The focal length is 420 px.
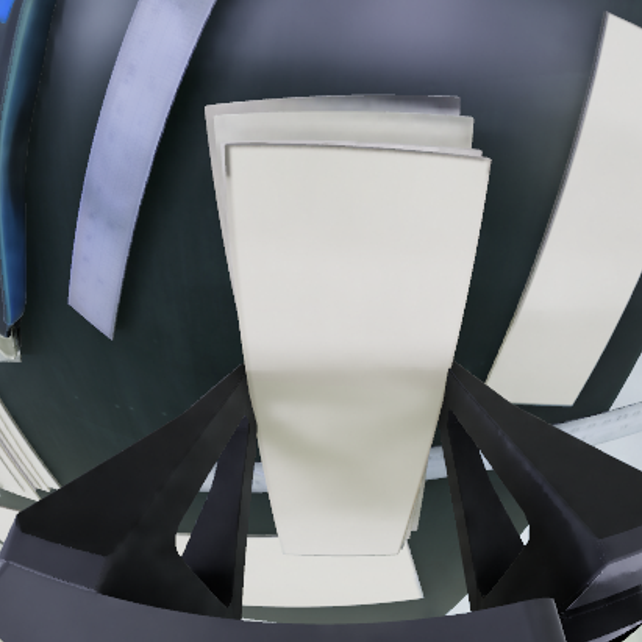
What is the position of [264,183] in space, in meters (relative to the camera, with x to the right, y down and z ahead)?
(-0.011, -0.026, 0.076)

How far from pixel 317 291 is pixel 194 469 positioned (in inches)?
1.75

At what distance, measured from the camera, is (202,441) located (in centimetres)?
7.3

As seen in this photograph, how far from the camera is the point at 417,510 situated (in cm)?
15.2

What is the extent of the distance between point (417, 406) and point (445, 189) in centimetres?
5.9

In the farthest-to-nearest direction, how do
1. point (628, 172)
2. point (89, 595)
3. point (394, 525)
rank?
point (394, 525)
point (628, 172)
point (89, 595)

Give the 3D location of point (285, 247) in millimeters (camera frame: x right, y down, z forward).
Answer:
(-7, -15, 84)

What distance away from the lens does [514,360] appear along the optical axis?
0.516 ft

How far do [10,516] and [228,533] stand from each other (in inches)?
15.82

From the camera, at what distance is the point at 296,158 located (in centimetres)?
7.3

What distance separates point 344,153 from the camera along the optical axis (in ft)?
0.237

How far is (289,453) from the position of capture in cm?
12.2

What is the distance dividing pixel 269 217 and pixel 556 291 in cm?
11.5

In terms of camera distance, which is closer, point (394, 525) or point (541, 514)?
point (541, 514)

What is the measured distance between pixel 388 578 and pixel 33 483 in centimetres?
27.8

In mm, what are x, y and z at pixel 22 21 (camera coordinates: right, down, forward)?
(-96, -87, 82)

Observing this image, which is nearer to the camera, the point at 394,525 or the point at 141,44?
the point at 141,44

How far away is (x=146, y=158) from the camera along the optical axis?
11.3 centimetres

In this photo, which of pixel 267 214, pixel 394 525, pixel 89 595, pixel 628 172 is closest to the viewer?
pixel 89 595

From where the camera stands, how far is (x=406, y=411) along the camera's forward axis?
0.110m

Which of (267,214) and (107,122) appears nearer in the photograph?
(267,214)

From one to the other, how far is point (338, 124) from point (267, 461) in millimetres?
98

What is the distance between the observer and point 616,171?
110mm
